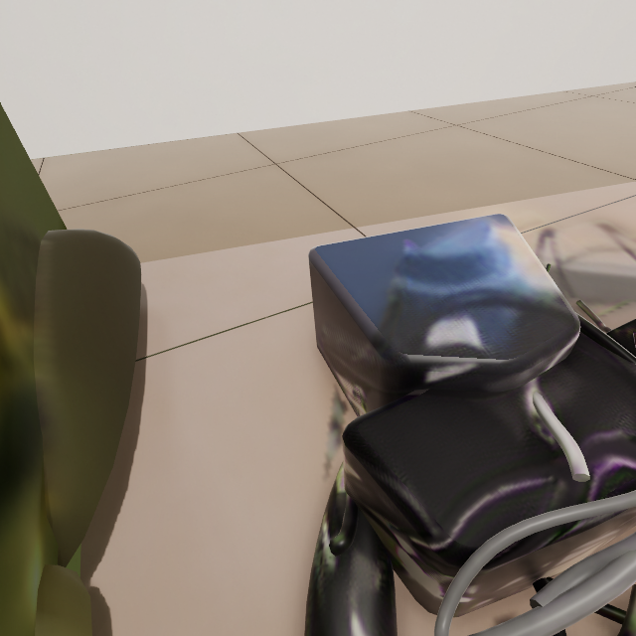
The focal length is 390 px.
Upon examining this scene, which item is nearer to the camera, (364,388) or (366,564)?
(366,564)

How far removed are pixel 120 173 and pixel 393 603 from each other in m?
0.76

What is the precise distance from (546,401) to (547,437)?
0.064 ft

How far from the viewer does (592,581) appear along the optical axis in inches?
4.65

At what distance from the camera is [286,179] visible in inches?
24.34

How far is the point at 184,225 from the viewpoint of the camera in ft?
1.69

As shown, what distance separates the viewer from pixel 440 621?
125 mm

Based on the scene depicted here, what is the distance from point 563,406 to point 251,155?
27.18 inches

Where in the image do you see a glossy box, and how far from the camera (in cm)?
(452, 310), 20.5 cm

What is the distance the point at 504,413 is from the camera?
0.575ft

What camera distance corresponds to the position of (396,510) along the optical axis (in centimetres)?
15.7

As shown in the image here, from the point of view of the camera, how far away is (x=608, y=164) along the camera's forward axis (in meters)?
0.58

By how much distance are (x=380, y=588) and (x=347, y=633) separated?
0.02 m

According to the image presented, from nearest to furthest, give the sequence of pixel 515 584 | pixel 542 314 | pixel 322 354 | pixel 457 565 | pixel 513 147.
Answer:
pixel 457 565 < pixel 515 584 < pixel 542 314 < pixel 322 354 < pixel 513 147

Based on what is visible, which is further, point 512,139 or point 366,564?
point 512,139

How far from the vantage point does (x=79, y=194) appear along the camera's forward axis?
628 millimetres

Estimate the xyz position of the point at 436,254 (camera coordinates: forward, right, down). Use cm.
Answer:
(24.7, 7.6, -4.0)

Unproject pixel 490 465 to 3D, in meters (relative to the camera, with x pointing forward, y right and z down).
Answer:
(0.158, 0.070, 0.060)
